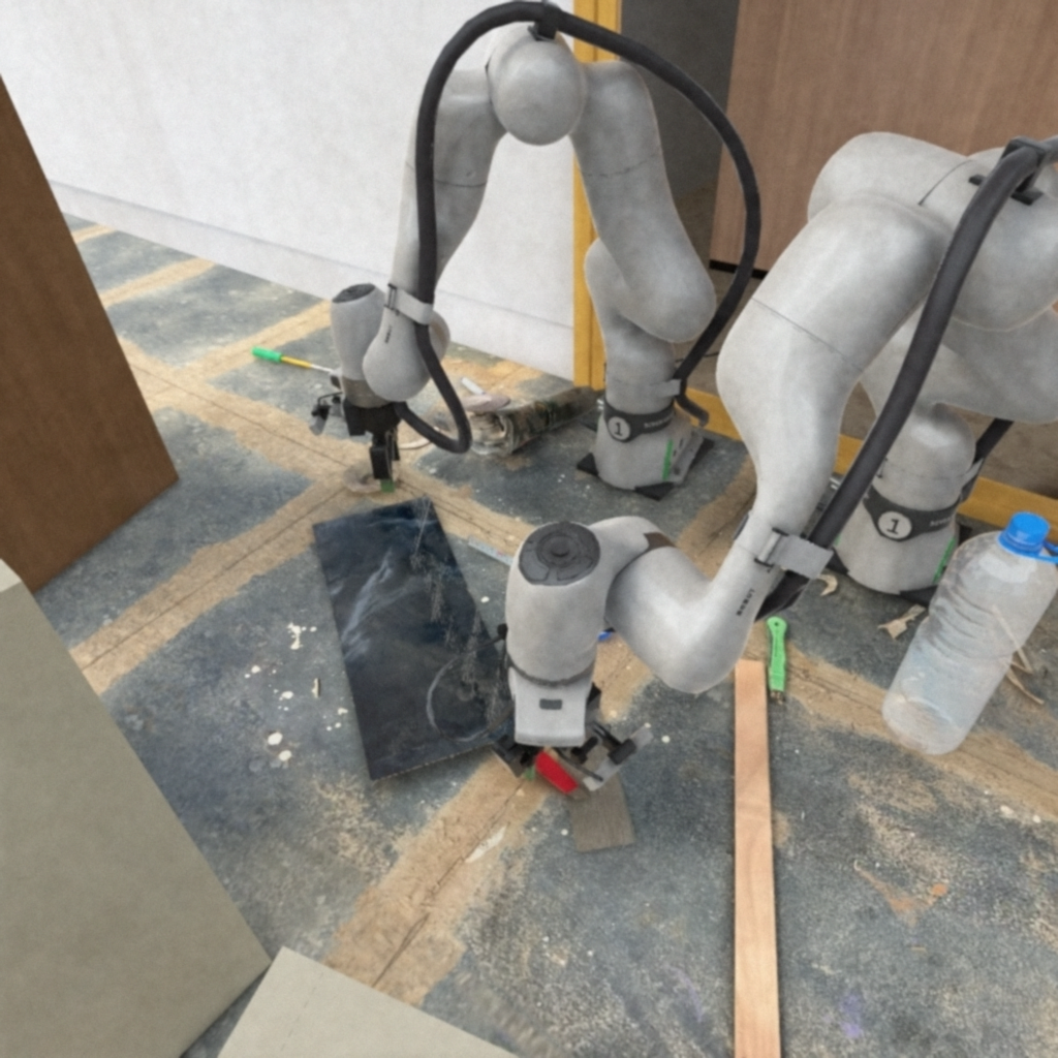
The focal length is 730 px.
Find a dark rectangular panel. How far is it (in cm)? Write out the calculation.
Position in the image: (381, 580)
Edges: (340, 642), (478, 610)
Apparent size = sqrt((478 - 340)^2 + (642 - 610)^2) = 142 px
True size: about 19.9 cm
Distance = focal length * true size / apparent size = 730 * 19.9 / 142 = 102.3 cm
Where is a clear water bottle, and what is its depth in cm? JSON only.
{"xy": [975, 632], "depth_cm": 71.5}
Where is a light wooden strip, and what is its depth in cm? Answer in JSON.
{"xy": [754, 937], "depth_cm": 70.3}
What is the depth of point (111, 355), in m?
1.161
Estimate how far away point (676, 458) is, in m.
1.290
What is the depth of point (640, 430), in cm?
119.2
